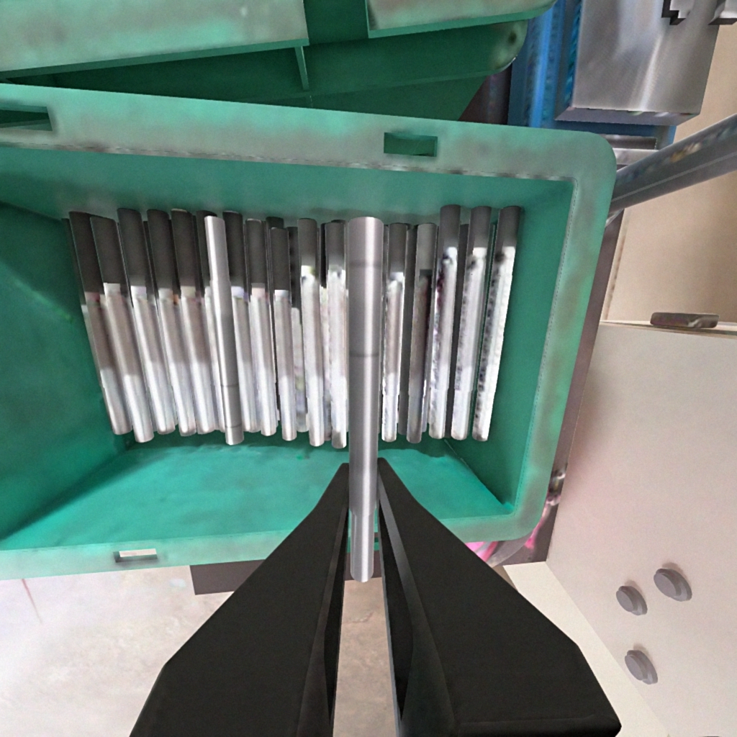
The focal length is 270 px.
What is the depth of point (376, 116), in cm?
10.4
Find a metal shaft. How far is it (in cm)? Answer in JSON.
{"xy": [481, 233], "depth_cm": 14.8}
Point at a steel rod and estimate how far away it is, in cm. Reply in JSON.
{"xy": [370, 273], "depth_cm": 8.3}
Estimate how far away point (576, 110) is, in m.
0.19
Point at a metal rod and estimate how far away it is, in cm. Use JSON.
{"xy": [224, 290], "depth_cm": 15.9}
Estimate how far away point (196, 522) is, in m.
0.15
